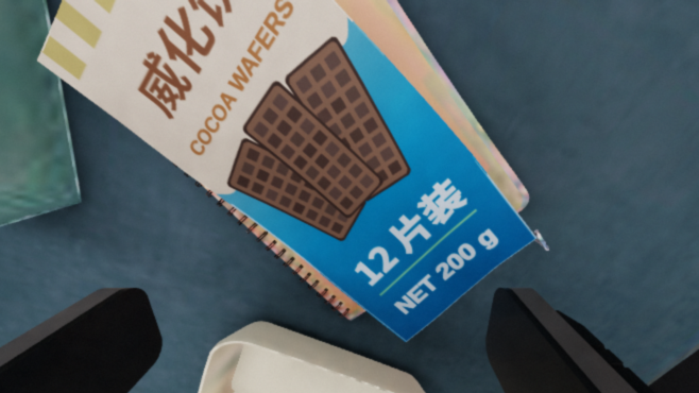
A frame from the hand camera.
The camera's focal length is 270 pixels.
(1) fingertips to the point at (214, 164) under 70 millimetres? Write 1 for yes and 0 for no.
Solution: 0
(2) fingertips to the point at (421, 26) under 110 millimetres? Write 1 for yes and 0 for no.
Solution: 0
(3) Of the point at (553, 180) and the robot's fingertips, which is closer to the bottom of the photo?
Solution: the robot's fingertips
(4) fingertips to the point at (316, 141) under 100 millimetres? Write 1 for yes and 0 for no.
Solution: 1
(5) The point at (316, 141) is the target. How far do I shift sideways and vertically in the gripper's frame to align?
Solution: 12 millimetres to the left and 39 millimetres up
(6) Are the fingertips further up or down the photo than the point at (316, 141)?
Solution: down
